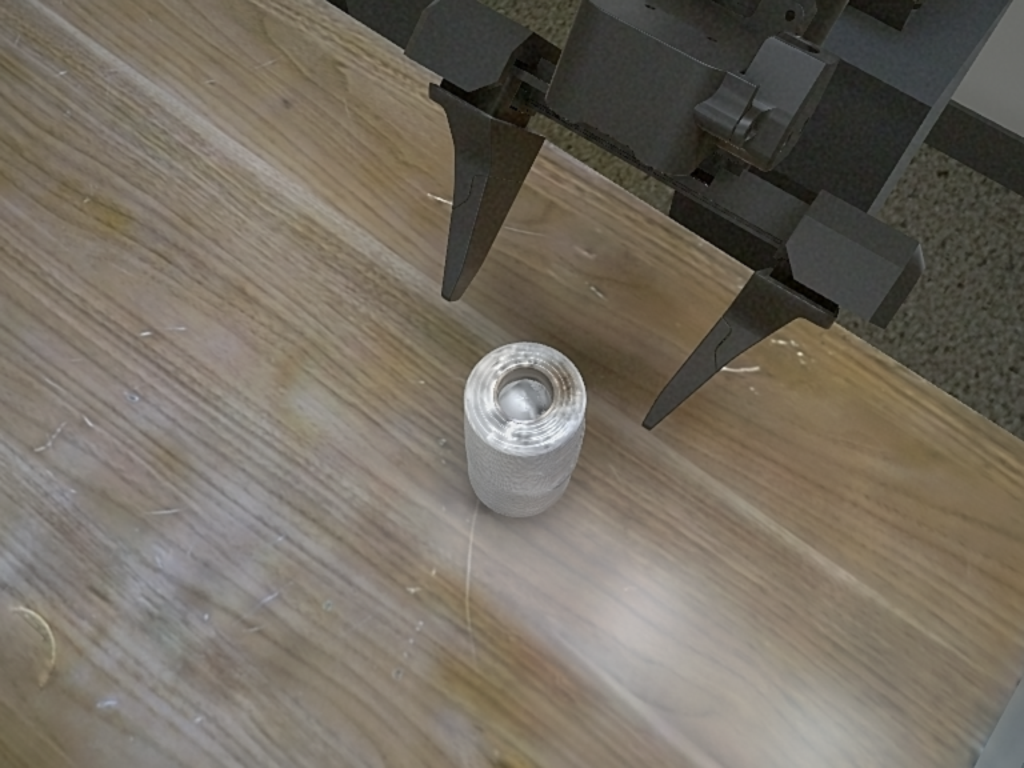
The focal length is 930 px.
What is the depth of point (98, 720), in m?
0.418
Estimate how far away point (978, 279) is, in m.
1.459
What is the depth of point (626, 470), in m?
0.455
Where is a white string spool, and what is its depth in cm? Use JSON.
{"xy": [535, 419], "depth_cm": 35.8}
